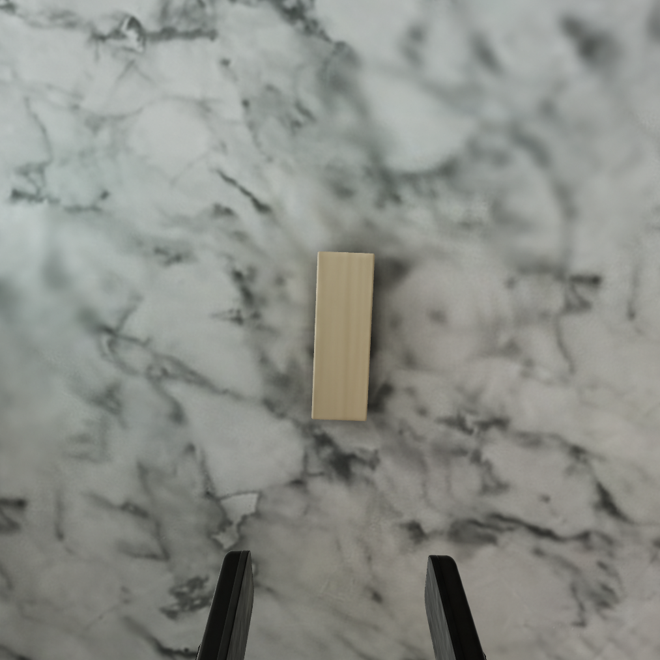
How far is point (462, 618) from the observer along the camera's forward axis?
83 millimetres

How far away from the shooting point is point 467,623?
82 mm

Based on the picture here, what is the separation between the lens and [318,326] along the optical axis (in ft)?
0.54

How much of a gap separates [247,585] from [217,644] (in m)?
0.02

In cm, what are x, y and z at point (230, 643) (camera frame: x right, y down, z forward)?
(-2.1, 6.7, 8.0)

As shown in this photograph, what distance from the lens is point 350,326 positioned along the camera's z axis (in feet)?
0.54

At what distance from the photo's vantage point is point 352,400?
168 millimetres

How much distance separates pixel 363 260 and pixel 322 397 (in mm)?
63

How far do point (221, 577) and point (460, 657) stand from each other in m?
0.06

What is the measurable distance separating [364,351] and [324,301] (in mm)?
28

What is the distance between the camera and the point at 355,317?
0.17m

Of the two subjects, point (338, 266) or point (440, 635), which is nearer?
point (440, 635)

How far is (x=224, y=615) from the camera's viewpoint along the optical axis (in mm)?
83

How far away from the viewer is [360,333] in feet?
0.54

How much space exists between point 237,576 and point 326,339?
0.10m

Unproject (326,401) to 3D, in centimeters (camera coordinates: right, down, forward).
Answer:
(-0.1, 3.2, 16.8)

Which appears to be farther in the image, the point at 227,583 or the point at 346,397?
the point at 346,397

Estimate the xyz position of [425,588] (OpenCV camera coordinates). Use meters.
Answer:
(0.027, 0.071, 0.104)

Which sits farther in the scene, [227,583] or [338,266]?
[338,266]

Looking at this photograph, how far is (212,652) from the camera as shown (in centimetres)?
7.7
